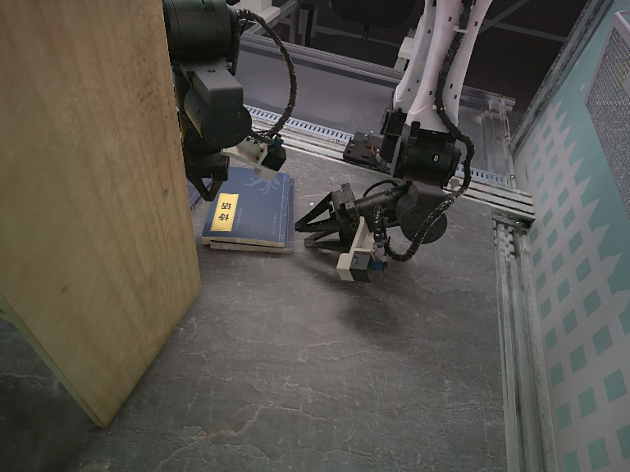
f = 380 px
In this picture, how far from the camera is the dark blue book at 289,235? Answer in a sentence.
The range from the camera to the dark blue book at 289,235 is 63.5 cm.
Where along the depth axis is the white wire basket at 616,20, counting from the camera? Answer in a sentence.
In this image, the depth of the white wire basket at 616,20 is roughly 33.8 cm.
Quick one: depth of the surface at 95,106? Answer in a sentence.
The picture puts the surface at 95,106 at a depth of 26.3 cm.
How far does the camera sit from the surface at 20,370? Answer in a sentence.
The picture puts the surface at 20,370 at a depth of 44.2 cm.
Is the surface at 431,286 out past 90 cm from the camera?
no
